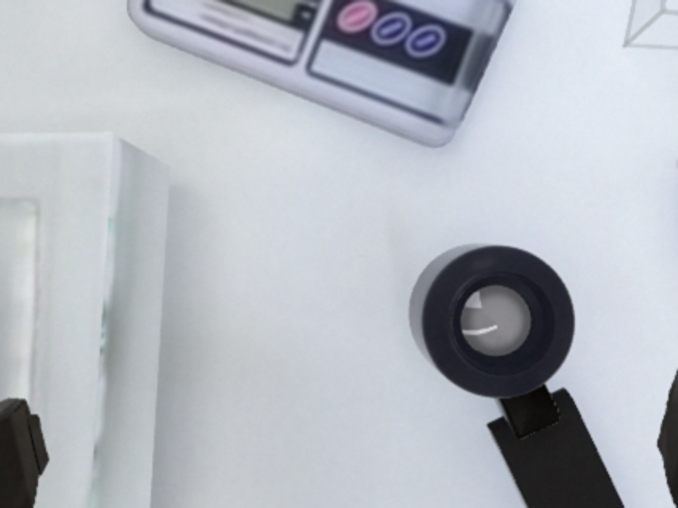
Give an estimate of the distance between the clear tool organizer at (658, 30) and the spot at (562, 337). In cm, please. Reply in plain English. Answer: Looks like 12.3 centimetres.
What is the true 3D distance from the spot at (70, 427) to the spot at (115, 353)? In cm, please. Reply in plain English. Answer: It comes to 2.4 centimetres.
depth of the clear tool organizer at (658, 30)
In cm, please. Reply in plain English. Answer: Roughly 22.0 centimetres.
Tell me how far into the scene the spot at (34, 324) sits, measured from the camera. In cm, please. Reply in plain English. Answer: Its depth is about 17.6 centimetres.
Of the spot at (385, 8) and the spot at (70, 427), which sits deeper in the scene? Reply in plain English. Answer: The spot at (385, 8) is the farther one.
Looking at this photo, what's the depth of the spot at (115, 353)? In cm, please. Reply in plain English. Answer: Its depth is about 18.5 centimetres.
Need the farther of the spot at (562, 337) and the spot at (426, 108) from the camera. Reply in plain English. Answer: Farther: the spot at (426, 108)
